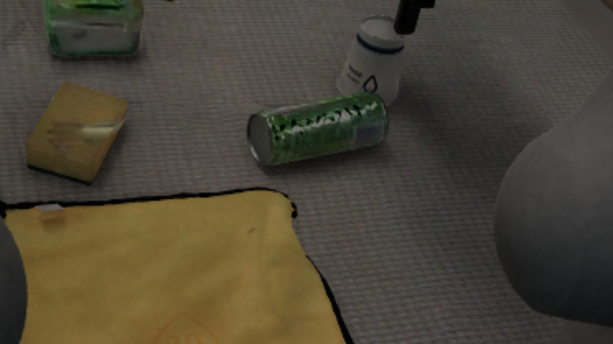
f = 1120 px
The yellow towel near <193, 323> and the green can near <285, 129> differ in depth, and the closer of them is the yellow towel.
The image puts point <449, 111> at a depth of 127.2cm.
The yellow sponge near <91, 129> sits 109.5cm from the camera.
